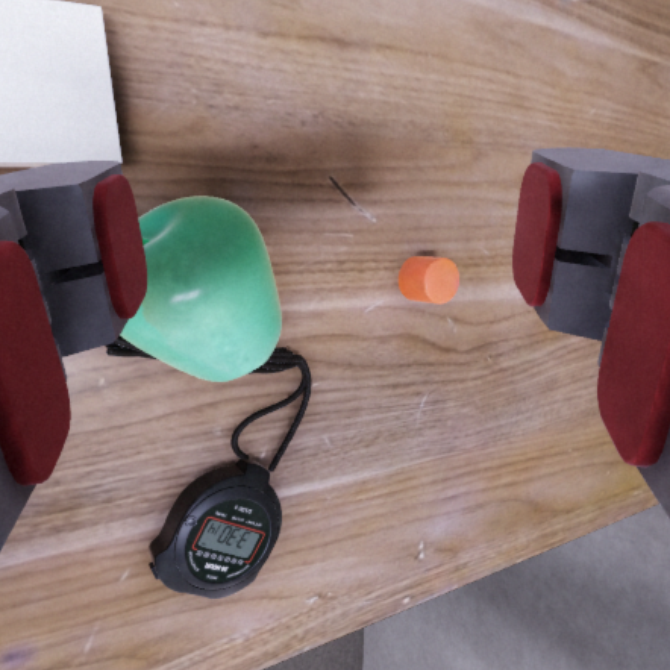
How far into the scene is the orange cap at (431, 284), counting from the camera (mm)? Number only.
297
If I'm looking through this camera, how far away is the green apple at (203, 281) (mm)? Number only.
187
Which is nearer to the camera, would you say: pixel (338, 646) or the black stopwatch at (209, 529)?
black stopwatch at (209, 529)
Please tell me the depth of pixel (426, 55) as seen from the camera. Use mm. Number only.
301
please estimate depth for pixel (276, 128)
Use mm. Number only.
264
